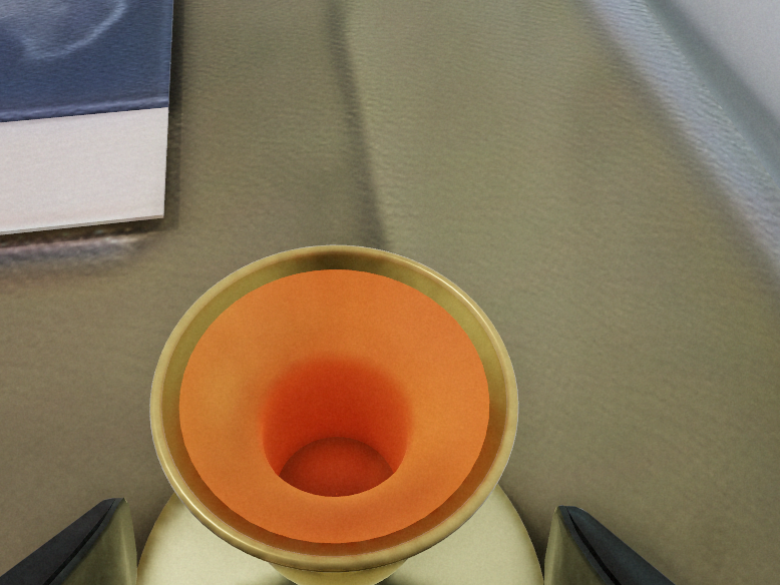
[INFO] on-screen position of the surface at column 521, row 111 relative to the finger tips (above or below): Above.
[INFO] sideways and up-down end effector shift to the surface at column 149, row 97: 0.06 m left; 0.04 m up.
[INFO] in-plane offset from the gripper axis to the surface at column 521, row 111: 0.06 m right; 0.03 m up.
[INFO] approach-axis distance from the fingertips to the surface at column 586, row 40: 0.18 m.
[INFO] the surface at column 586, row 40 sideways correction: 0.09 m right.
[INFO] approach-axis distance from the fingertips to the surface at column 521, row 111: 0.15 m.
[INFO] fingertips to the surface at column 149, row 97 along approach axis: 0.14 m.
